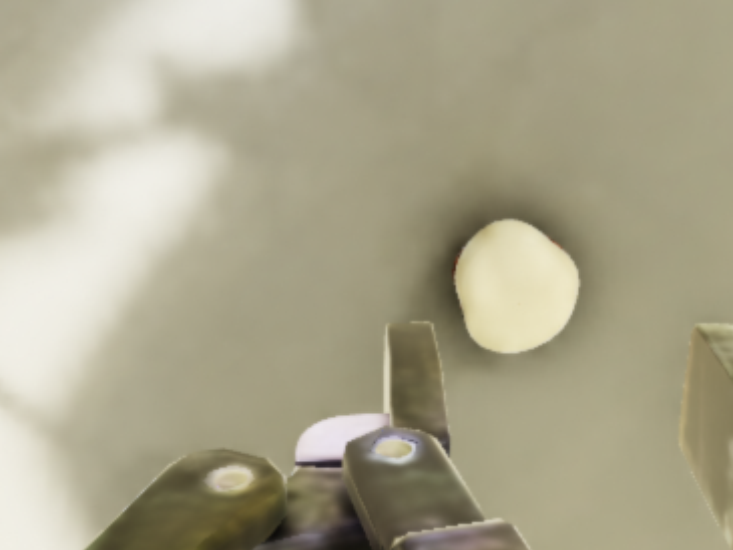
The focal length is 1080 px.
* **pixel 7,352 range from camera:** 21.6 cm
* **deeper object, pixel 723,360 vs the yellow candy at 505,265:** The yellow candy at 505,265
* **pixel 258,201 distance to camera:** 20.5 cm
